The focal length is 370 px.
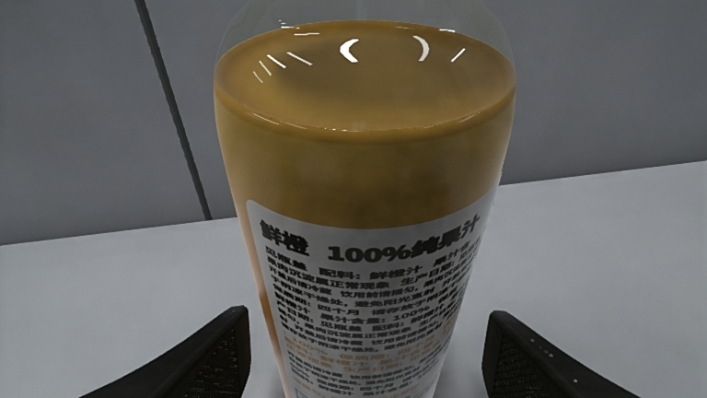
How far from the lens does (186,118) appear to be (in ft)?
0.641

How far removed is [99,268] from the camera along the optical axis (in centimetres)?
20.4

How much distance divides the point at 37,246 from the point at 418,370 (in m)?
0.238

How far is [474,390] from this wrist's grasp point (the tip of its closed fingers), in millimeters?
69

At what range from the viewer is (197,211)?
234 mm

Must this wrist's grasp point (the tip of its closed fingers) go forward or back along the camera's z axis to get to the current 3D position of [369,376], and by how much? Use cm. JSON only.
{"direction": "back", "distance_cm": 3.9}

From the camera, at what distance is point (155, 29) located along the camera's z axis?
6.59 inches

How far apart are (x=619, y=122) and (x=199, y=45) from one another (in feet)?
0.860

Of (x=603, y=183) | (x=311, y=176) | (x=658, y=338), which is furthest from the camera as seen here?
(x=603, y=183)

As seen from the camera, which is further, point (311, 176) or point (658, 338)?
point (658, 338)

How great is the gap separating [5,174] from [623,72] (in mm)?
353

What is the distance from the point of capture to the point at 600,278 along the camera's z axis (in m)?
0.199

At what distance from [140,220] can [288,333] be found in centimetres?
19.4

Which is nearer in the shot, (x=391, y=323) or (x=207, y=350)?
(x=391, y=323)

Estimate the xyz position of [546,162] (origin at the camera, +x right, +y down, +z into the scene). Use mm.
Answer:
(135, -26, 262)

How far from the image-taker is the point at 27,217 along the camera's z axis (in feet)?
0.705

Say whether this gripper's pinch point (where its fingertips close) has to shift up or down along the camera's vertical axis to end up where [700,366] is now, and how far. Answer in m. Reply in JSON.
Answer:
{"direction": "down", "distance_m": 0.030}

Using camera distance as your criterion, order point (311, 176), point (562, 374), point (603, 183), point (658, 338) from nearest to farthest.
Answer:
point (311, 176), point (562, 374), point (658, 338), point (603, 183)

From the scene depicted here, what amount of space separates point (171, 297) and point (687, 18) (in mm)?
319

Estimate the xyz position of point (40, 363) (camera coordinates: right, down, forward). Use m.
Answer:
(-0.137, 0.072, 0.164)

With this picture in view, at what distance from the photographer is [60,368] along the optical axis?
6.37 inches

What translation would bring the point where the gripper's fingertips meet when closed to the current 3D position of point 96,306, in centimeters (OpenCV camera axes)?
(-13.2, 1.0, 6.7)

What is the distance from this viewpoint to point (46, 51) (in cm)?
16.5

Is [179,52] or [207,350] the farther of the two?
[179,52]

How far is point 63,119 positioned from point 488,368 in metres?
0.216

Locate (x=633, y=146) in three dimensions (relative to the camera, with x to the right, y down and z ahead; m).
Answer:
(0.201, -0.038, 0.268)

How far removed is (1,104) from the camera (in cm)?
17.5
